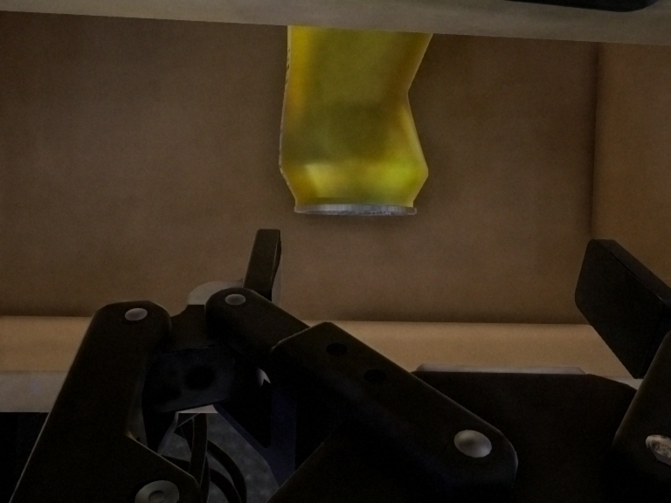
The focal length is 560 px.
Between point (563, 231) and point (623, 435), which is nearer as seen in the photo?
point (623, 435)

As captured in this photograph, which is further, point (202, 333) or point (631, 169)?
point (631, 169)

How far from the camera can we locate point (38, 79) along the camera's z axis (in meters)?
0.271

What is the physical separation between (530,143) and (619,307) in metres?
0.165

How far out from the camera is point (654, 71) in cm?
24.2

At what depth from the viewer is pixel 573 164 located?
290mm

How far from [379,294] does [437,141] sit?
0.084 m

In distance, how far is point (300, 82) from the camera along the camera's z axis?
22.6 cm

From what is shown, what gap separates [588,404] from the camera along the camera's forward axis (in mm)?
91

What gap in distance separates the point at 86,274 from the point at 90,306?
0.016m

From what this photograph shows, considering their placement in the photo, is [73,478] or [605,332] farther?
[605,332]

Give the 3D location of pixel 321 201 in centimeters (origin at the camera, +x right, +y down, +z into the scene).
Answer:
(-0.5, -2.0, 22.7)

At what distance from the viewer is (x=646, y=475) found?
0.234 ft

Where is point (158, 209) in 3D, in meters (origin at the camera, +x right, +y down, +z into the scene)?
(-0.088, -0.021, 0.277)

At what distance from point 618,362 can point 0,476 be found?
0.222 meters

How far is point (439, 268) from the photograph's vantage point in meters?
0.287

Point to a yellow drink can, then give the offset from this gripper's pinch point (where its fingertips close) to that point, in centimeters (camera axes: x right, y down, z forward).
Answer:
(379, 154), offset (-1.0, -3.6, 4.9)

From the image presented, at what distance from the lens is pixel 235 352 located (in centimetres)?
11.1
